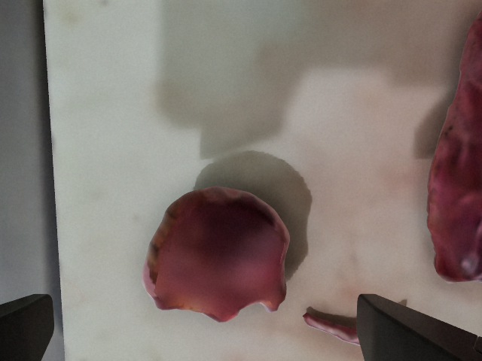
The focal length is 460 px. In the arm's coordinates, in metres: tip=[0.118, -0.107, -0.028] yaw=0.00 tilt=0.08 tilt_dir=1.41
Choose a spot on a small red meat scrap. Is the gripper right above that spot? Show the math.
Small red meat scrap: pixel (210, 265)
Where the gripper would land: (213, 270)
Gap right in the image ~ 0.000 m
Gap up in the image ~ 0.002 m
Image right, in the arm's axes = (cos(yaw), sin(yaw)) = (cos(0.00), sin(0.00)) = (1.000, 0.000)
Image up, in the arm's axes = (-sin(yaw), cos(yaw)) = (0.000, 1.000)
Move = gap right * image right + gap up * image up = 0.000 * (1.000, 0.000) + 0.002 * (0.000, 1.000) = (0.000, 0.002) m
Target = tip + move = (0.118, -0.107) + (0.000, 0.002) = (0.118, -0.105) m
Distance to move = sqrt(0.000**2 + 0.002**2) = 0.002 m
Lined up (within 0.02 m)? 0.002 < 0.02, so yes
